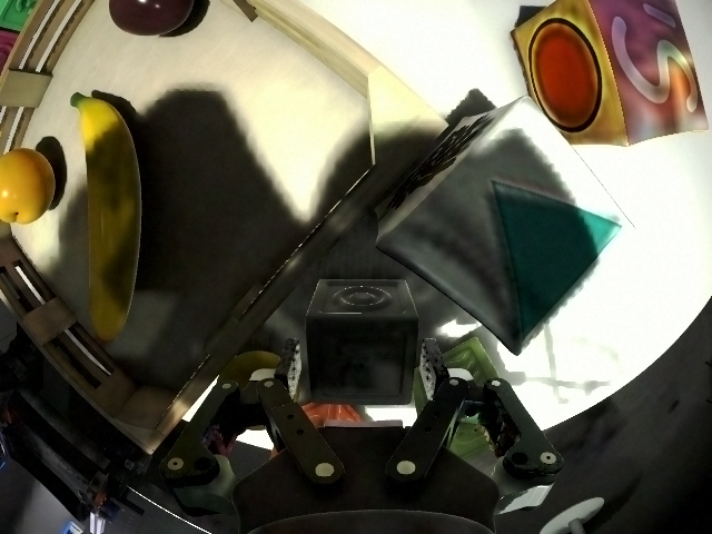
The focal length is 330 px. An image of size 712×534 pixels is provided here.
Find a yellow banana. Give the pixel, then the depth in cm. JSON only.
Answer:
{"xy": [119, 256], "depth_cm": 16.3}

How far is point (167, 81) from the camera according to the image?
0.16 meters

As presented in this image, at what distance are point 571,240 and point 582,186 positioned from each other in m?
0.02

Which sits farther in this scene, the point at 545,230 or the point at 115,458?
the point at 115,458

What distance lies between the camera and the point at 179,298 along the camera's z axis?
7.98 inches

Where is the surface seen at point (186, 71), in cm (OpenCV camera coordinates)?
(-10.4, -12.0, 15.8)

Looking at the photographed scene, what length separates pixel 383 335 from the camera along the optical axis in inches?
6.05

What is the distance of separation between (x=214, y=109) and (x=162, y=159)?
46 millimetres

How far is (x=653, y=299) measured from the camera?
20.3 cm

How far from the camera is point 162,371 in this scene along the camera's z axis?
0.22 m

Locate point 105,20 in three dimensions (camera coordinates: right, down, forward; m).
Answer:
(-0.184, -0.181, 0.141)

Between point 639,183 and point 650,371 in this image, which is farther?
point 650,371

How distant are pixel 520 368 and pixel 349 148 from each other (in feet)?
0.65

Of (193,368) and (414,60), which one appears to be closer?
(414,60)

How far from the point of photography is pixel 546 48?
0.406ft

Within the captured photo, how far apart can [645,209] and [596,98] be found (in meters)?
0.14

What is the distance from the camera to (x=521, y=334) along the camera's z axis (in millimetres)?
121

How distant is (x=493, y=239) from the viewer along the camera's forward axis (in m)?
0.11
